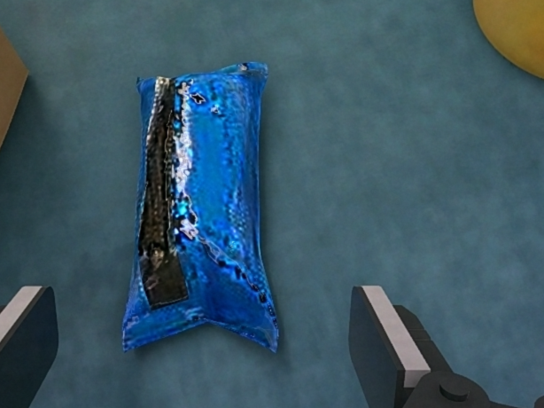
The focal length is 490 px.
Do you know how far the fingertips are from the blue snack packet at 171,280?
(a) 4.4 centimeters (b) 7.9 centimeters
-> (a)
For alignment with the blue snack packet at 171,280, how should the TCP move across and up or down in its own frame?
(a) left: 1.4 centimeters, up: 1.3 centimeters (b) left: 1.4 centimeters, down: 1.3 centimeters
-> (b)
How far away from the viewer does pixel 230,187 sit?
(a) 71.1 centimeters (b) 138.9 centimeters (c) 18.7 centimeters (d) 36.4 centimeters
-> (c)
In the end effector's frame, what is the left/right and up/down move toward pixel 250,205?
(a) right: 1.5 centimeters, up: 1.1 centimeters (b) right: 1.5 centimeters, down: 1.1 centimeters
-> (a)
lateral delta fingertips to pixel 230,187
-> right: 0.8 centimeters
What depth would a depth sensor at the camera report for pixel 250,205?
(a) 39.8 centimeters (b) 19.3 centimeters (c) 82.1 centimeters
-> (b)
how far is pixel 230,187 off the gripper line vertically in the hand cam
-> up: 1.9 centimeters
